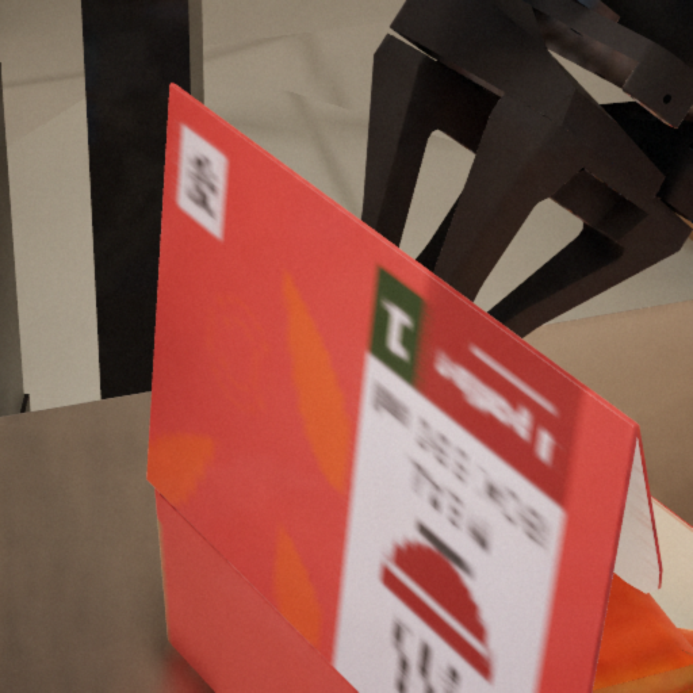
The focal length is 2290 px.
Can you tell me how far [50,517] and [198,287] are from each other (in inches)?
5.54

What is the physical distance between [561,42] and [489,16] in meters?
0.038

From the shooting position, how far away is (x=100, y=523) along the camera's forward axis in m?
0.646

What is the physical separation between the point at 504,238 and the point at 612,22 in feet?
0.194

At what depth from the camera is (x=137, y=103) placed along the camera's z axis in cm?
98.9

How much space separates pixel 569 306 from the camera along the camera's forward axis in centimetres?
58.9

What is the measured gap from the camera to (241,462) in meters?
0.531

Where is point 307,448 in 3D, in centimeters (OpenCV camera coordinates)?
(-0.8, 2.2, 50.4)

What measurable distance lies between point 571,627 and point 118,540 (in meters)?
0.232

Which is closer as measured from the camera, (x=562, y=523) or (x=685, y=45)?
(x=562, y=523)

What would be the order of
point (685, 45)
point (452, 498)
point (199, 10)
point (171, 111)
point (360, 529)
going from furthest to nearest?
point (199, 10) → point (685, 45) → point (171, 111) → point (360, 529) → point (452, 498)

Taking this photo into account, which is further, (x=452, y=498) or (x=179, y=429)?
(x=179, y=429)

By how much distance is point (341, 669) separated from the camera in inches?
20.08

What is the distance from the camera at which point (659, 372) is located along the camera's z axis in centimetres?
72.0

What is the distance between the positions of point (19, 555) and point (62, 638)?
3.9cm

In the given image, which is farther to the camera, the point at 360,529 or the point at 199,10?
the point at 199,10

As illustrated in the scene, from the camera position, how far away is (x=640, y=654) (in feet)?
1.729

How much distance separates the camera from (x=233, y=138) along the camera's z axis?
505 millimetres

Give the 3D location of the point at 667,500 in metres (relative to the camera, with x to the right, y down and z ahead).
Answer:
(0.093, 0.044, 0.660)

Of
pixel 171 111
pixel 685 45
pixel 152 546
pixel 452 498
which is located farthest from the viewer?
pixel 152 546

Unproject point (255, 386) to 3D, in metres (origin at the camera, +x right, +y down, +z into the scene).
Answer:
(-0.021, 0.009, 0.518)

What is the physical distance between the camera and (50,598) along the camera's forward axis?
24.26 inches

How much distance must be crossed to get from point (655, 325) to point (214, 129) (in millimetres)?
271
